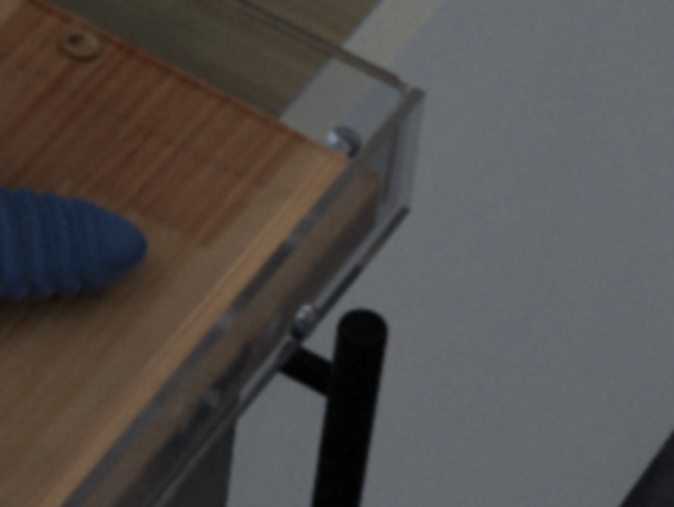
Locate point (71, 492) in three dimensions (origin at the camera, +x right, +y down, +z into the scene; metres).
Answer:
(-0.045, 0.041, 0.668)

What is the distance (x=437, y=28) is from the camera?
3.025ft

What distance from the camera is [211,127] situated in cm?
72.5

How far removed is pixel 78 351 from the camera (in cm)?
68.8

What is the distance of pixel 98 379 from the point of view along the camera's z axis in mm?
684

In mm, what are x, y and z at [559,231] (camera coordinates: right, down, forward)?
(64, -6, 1124)

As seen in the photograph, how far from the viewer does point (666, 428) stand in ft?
4.606

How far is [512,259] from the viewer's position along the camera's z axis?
3.572ft

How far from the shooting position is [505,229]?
1067 millimetres

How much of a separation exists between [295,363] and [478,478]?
257 millimetres

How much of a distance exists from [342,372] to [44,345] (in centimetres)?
23.3

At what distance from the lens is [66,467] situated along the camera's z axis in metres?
0.671

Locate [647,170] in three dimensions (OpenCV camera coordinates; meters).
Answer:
(0.094, -0.025, 1.188)

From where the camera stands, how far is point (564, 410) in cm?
123.9
